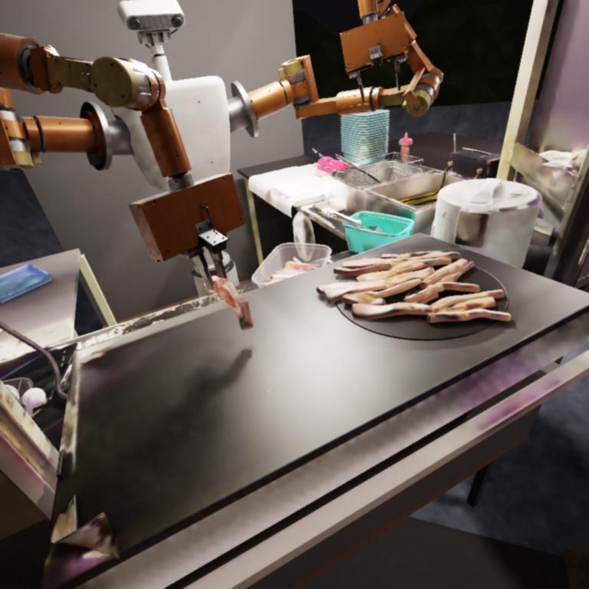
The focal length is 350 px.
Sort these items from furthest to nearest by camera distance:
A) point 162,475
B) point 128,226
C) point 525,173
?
point 128,226
point 525,173
point 162,475

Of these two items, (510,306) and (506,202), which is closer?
(510,306)

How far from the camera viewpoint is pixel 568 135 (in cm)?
97.0

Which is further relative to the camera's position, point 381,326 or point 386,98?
point 386,98

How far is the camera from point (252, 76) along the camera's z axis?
2.10m

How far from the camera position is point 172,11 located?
0.88 metres

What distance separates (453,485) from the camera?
134.4 cm

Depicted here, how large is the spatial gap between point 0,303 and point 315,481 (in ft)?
3.79

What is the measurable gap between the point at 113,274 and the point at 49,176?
2.149 ft

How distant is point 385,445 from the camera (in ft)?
1.58

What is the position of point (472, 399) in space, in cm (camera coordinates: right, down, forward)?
(27.2, 16.1, 53.8)

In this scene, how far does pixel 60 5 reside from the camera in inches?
63.56

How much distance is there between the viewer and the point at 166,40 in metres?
0.94

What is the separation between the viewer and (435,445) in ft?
1.80

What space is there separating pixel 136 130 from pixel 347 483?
1104 millimetres

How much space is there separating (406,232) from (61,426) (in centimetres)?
93.8

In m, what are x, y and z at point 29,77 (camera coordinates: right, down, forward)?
(-0.321, -0.263, 0.425)
